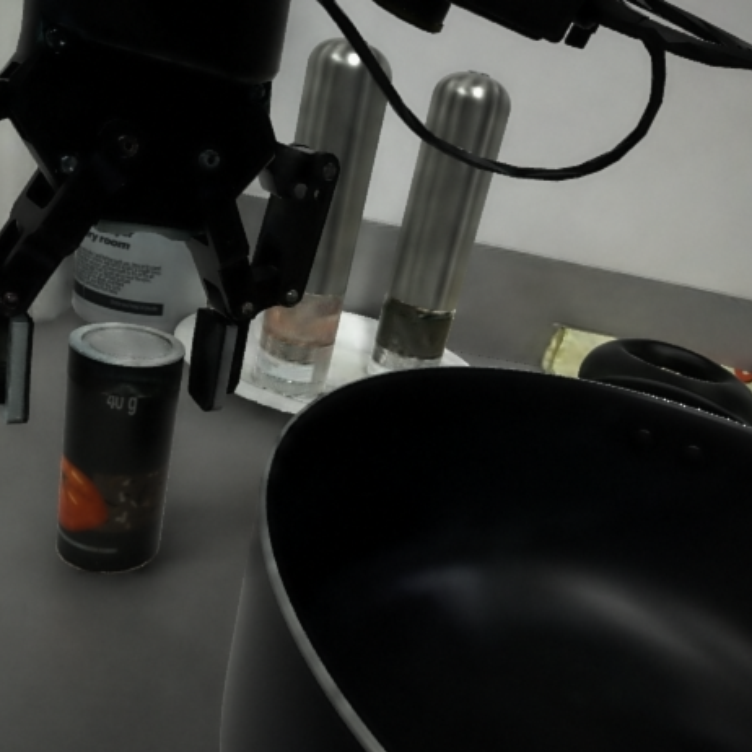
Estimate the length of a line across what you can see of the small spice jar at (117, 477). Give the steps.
Physical span ~ 3.9 cm
Edge pixels: (60, 472), (167, 483)
Span in pixels = sqrt((167 - 60)**2 + (483 - 472)**2) = 108 px
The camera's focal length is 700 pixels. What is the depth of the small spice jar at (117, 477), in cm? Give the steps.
Distance from the camera = focal length * physical span / span in pixels = 700 * 3.9 / 108 = 25.3 cm
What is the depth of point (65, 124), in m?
0.20
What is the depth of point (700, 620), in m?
0.30
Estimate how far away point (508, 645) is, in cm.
28.7
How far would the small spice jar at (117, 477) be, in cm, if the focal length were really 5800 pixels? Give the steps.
Distance from the camera = focal length * physical span / span in pixels = 5800 * 3.9 / 108 = 209.4 cm
